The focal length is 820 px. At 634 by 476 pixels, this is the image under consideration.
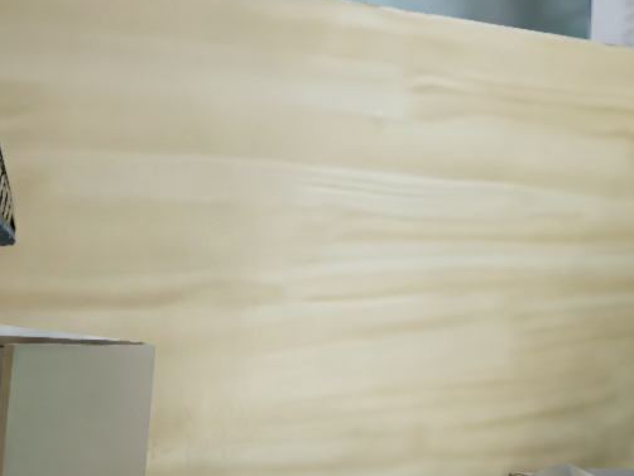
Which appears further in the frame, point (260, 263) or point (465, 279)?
point (465, 279)

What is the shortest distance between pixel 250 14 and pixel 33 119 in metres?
0.099

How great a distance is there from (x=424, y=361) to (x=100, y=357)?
0.724 ft

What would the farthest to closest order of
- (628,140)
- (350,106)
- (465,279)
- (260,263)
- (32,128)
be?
(628,140)
(465,279)
(350,106)
(260,263)
(32,128)

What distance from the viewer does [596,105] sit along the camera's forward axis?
43.8 centimetres

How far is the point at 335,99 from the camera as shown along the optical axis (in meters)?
0.359

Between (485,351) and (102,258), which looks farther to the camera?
(485,351)

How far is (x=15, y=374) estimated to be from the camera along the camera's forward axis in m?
0.156

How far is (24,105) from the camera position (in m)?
0.297

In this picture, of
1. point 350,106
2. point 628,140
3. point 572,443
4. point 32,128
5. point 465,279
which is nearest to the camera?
point 32,128

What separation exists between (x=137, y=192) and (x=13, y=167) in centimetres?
4.4

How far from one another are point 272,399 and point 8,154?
0.138 m

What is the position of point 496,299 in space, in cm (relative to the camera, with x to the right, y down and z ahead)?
(8.8, 3.0, 39.7)

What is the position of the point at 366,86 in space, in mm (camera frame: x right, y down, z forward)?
(22, -67, 368)

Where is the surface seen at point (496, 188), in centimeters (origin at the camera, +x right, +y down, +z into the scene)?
(8.8, -2.4, 40.1)

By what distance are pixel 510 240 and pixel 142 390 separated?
0.835 feet

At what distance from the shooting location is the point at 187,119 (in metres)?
0.326

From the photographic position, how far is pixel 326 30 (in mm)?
359

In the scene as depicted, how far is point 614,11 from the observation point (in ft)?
2.185

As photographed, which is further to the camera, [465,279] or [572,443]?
[572,443]

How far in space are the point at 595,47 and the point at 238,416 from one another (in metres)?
0.274

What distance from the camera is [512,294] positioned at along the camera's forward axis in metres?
0.402

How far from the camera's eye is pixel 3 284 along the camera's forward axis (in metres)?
0.289
